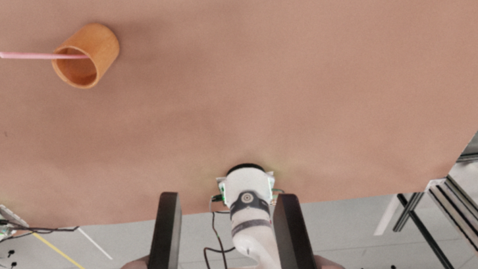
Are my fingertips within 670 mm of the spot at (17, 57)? yep
